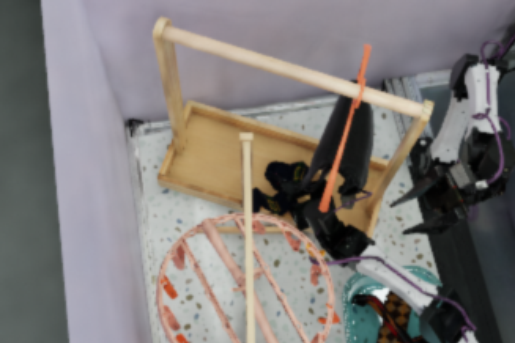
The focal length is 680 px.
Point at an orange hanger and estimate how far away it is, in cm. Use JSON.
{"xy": [325, 208], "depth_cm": 137.1}
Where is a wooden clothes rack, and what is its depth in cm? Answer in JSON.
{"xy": [214, 158], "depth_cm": 180.1}
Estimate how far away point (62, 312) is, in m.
2.396
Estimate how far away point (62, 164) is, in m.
0.831
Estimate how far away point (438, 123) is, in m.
1.883
